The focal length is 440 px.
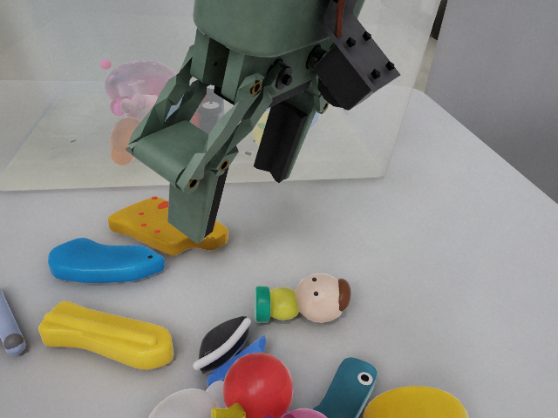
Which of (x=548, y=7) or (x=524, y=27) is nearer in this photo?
(x=548, y=7)

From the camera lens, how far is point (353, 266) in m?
0.292

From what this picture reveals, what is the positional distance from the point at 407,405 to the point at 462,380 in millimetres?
74

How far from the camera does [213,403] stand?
7.13 inches

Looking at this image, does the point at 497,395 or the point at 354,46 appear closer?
the point at 354,46

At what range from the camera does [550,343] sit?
0.245 metres

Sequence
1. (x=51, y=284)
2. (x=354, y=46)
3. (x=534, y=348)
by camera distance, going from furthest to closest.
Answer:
(x=51, y=284) → (x=534, y=348) → (x=354, y=46)

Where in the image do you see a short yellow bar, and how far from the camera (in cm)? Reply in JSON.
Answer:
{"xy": [89, 333], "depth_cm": 21.7}

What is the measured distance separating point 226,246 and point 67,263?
99 millimetres

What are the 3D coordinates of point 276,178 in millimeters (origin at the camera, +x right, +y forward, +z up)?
(-1, 283, 20)

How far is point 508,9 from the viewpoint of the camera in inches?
39.37

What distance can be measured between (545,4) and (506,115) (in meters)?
0.235

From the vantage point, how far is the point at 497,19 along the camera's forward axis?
3.416 ft

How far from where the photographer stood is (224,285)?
271mm

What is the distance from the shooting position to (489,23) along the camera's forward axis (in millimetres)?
1071

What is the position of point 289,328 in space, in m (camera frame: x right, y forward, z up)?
(0.006, 0.244, -0.067)

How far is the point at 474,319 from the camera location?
258 mm

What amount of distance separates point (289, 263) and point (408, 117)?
0.314 metres
